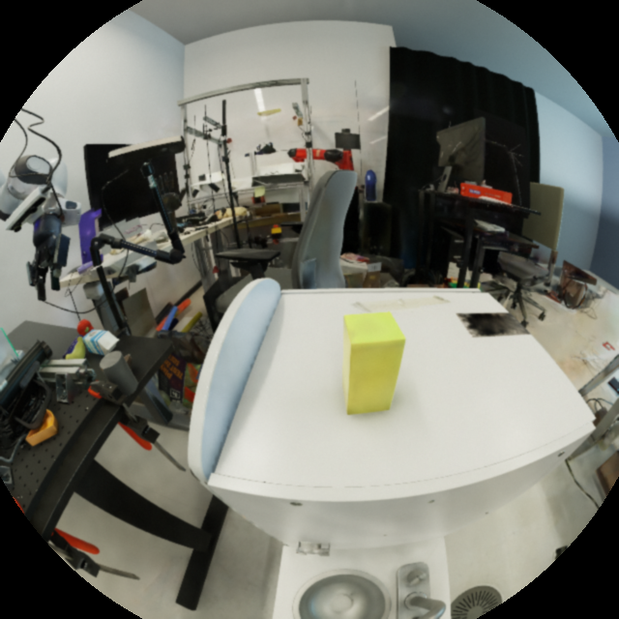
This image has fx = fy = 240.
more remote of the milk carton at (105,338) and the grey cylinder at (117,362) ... The milk carton
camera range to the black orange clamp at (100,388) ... 26 centimeters
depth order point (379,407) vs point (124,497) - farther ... Point (124,497)
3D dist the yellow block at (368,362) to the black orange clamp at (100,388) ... 39 centimeters
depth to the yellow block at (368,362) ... 13 centimeters
